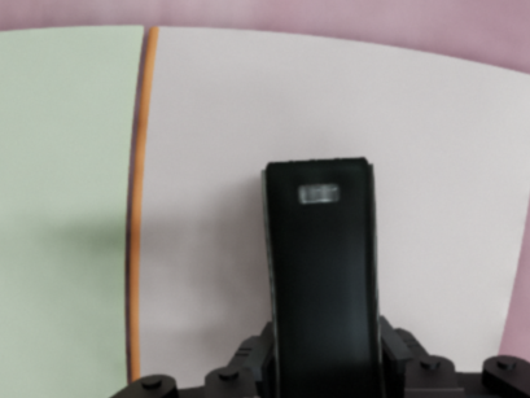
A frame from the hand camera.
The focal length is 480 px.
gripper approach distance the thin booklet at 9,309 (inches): 1.1
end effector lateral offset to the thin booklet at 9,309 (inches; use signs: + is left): 5.3
